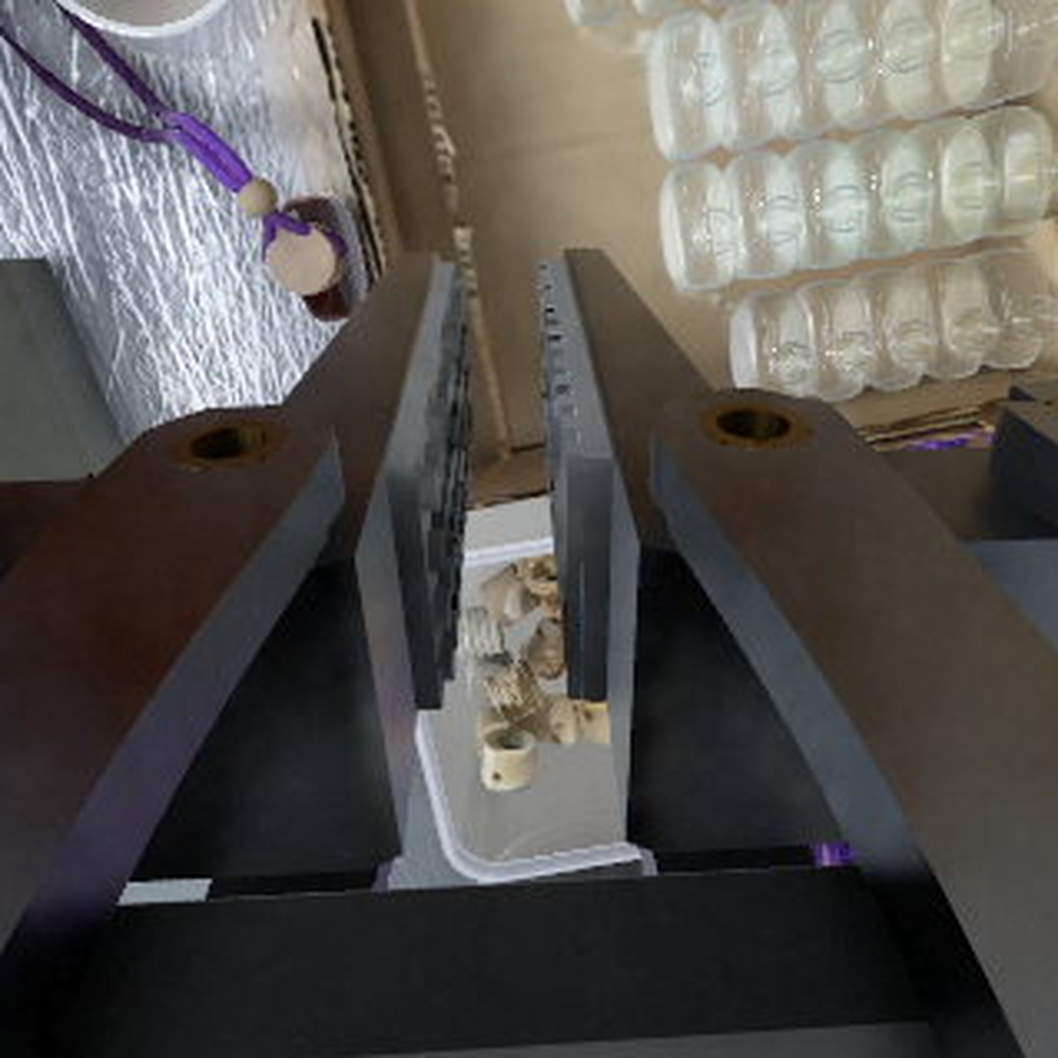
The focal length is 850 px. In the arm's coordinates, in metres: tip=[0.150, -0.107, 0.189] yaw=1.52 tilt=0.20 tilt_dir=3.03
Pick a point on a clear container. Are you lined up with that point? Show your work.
Clear container: pixel (754, 323)
Where the gripper would land: (501, 272)
Error right in the picture ~ 0.080 m
Error up in the picture ~ -0.015 m
Picture right, in the arm's axes = (cos(yaw), sin(yaw)) = (cos(1.52), sin(1.52)) = (0.051, 0.999)
Picture up, in the arm's axes = (-sin(yaw), cos(yaw)) = (-0.999, 0.051)
Move = error right * picture right + error up * picture up = 0.080 * (0.051, 0.999) + (-0.015) * (-0.999, 0.051) = (0.019, 0.079) m
Goal = tip + move = (0.150, -0.107) + (0.019, 0.079) = (0.169, -0.028) m
Distance to move = sqrt(0.019**2 + 0.079**2) = 0.081 m
Lined up (within 0.02 m)? 0.081 >= 0.02, so no
